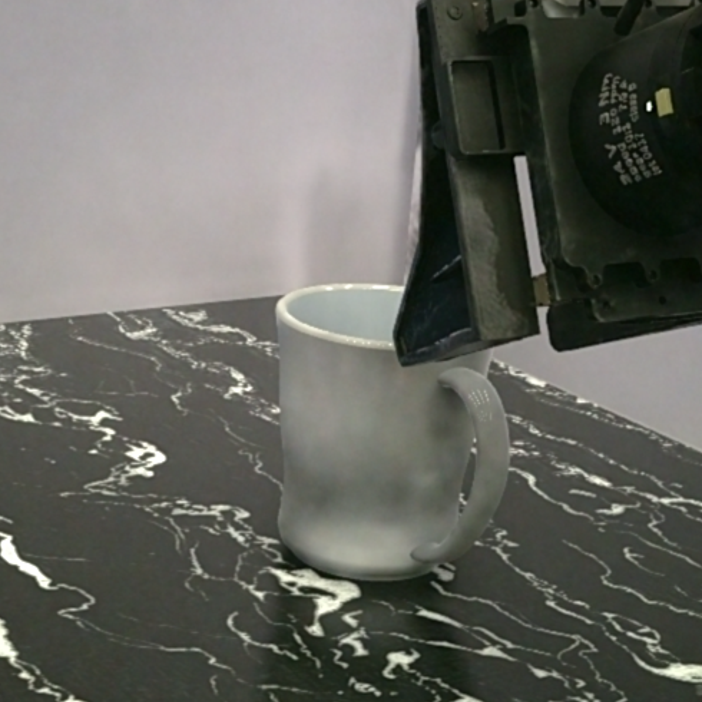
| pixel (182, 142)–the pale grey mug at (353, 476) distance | 16 inches |
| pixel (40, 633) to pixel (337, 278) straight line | 21 inches |
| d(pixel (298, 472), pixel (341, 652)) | 3 inches |
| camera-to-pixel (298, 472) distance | 27 inches |
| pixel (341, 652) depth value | 25 inches |
